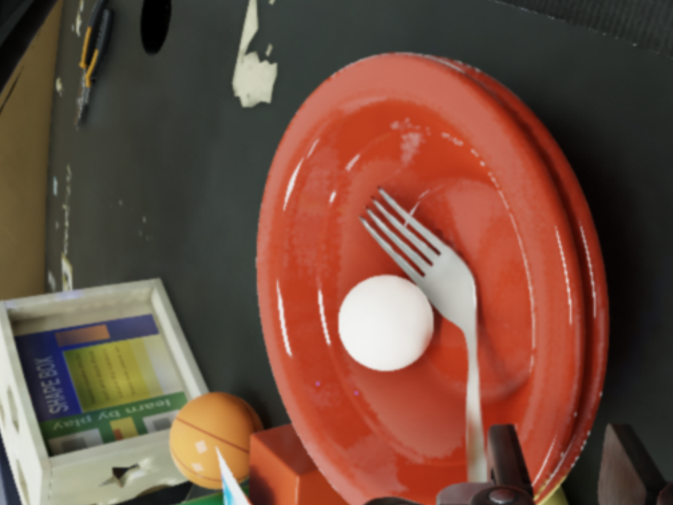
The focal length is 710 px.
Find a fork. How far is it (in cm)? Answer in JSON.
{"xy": [462, 295], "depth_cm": 27.8}
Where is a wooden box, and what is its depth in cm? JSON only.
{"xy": [117, 385], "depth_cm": 48.4}
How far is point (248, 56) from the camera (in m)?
0.394
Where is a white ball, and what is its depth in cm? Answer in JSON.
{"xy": [371, 331], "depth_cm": 27.5}
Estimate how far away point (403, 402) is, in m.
0.302
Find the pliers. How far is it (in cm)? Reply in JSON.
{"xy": [84, 90], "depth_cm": 61.4}
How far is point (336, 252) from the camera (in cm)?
30.6
